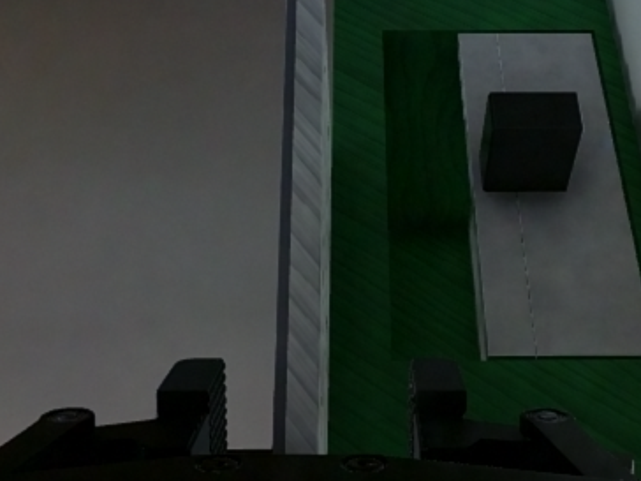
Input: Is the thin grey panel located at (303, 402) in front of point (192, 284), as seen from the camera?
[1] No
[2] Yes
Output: [2] Yes
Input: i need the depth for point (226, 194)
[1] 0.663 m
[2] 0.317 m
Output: [1] 0.663 m
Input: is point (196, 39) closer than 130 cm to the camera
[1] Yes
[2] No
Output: [1] Yes
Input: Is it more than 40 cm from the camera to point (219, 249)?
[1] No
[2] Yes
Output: [2] Yes
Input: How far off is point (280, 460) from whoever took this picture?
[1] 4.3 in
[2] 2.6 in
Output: [1] 4.3 in
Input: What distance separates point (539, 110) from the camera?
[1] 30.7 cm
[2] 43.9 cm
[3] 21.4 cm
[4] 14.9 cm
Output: [3] 21.4 cm
